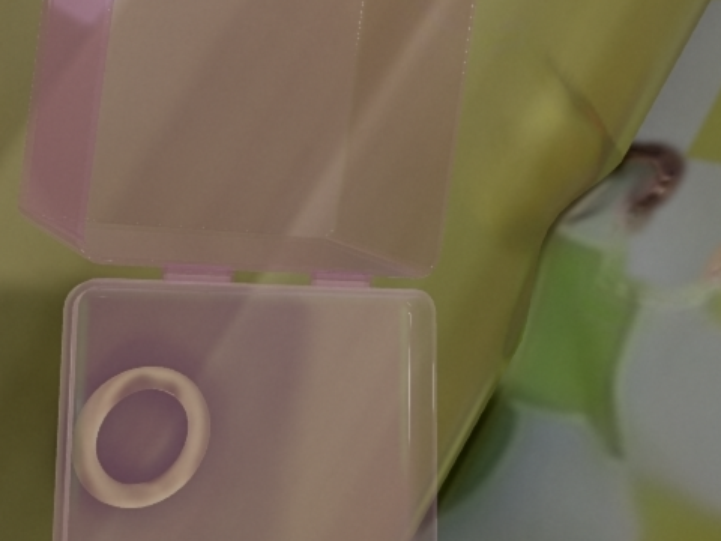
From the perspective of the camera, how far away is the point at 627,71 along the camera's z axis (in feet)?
1.234

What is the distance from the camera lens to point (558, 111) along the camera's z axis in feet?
1.185

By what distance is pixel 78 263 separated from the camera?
0.280m

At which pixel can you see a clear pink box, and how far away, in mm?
(293, 104), 303 mm

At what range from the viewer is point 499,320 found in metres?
0.364

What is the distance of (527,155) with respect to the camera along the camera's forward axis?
35.7 cm

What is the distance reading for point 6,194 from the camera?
26.7 cm

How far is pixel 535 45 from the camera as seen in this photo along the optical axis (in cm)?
35.0
